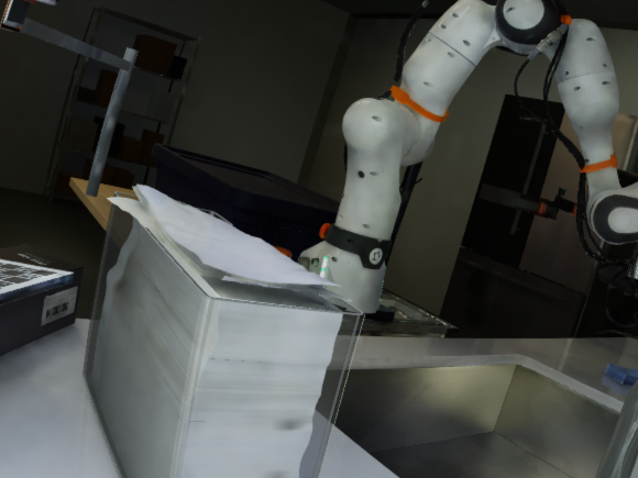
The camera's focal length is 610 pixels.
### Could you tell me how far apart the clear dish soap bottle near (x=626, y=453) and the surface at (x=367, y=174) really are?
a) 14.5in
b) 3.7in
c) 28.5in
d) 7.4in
c) 28.5in

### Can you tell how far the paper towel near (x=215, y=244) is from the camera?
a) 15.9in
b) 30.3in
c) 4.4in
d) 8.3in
a) 15.9in

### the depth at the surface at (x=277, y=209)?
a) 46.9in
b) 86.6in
a) 46.9in

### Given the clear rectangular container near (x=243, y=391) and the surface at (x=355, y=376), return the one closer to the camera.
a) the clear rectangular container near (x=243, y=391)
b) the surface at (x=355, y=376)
a) the clear rectangular container near (x=243, y=391)

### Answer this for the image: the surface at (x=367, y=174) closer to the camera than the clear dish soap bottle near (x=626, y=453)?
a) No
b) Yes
a) No

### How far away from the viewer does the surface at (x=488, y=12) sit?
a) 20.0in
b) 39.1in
b) 39.1in

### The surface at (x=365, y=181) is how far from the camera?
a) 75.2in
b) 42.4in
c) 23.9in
b) 42.4in

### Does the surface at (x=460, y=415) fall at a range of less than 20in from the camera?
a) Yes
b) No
b) No

